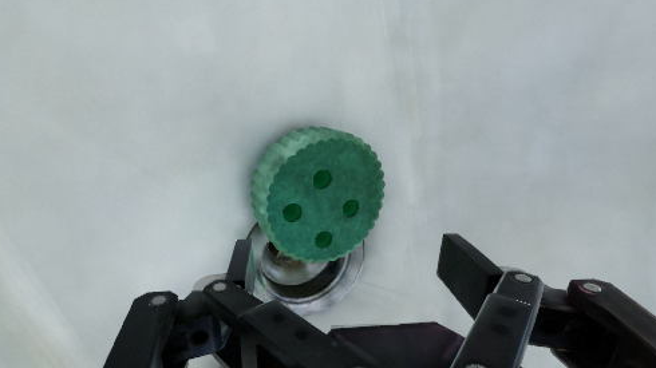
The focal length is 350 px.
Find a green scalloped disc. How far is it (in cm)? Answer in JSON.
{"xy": [312, 220], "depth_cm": 25.2}
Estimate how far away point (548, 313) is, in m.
0.112
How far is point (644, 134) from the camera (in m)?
0.159
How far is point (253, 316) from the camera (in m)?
0.094
